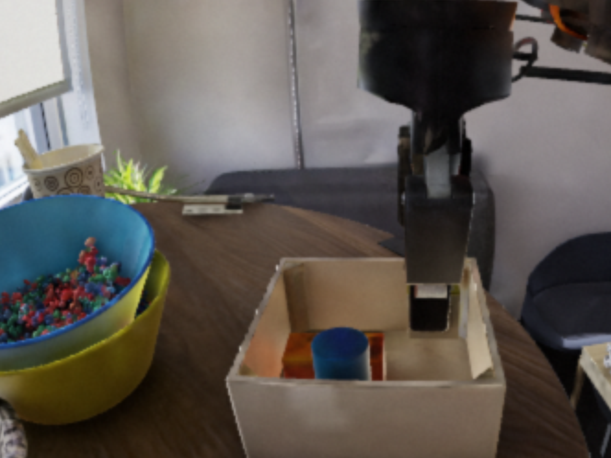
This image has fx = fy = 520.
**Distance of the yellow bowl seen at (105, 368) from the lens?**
roughly 28.4 centimeters

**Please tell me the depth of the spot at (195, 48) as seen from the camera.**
roughly 163.3 centimeters

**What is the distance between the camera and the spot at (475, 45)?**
roughly 20.1 centimeters

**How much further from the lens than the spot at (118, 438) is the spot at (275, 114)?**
roughly 139.1 centimeters

